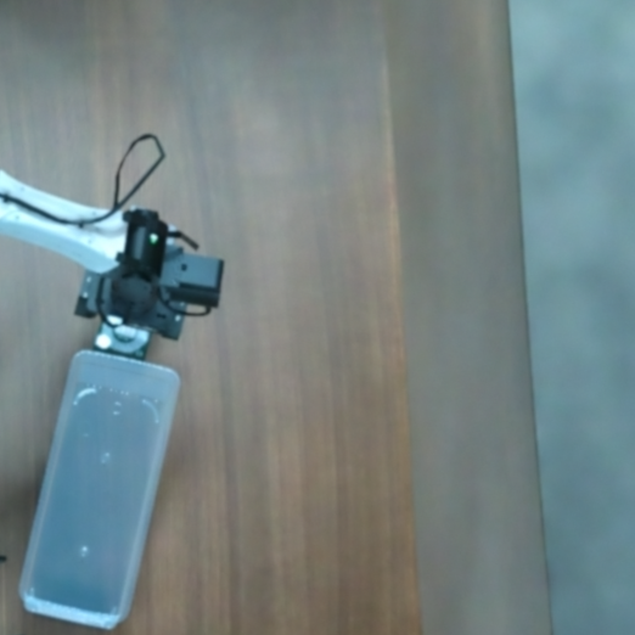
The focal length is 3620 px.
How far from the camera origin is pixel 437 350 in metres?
4.217

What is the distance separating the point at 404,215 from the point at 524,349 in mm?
781

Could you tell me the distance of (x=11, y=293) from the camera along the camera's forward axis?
440.3cm

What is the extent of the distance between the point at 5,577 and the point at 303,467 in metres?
0.386

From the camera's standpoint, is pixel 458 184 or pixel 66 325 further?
pixel 66 325

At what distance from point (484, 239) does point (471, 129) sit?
14.6 centimetres

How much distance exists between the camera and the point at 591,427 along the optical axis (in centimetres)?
523.1

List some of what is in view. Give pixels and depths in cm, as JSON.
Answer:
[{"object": "clear plastic container", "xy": [93, 541], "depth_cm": 432.0}]

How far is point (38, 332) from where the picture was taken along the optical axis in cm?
439.3

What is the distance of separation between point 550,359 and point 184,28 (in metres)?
0.974

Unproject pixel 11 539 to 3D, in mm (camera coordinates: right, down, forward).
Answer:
(-365, 265, 4312)

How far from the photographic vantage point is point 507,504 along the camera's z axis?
3.798m

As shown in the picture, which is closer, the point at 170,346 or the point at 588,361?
the point at 170,346

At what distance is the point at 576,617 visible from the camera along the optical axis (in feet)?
16.872

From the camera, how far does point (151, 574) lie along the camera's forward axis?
432.1cm

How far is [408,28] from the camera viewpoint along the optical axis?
4401 millimetres

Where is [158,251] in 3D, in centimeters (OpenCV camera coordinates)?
(-18.0, -7.5, 410.0)
